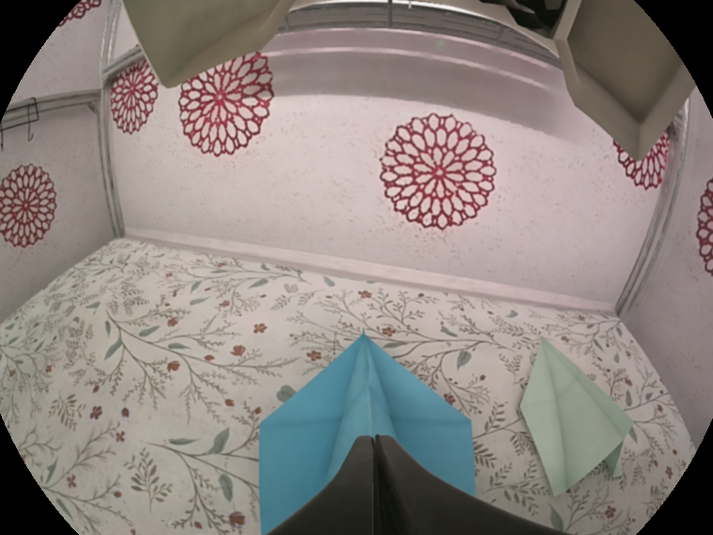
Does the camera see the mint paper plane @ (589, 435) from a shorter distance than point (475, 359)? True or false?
True.

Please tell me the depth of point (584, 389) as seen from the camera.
17.5 cm.

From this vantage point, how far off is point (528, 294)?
I'd estimate 40.2 cm.

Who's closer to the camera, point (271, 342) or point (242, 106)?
Point (271, 342) is closer.

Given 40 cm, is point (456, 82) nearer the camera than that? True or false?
True.

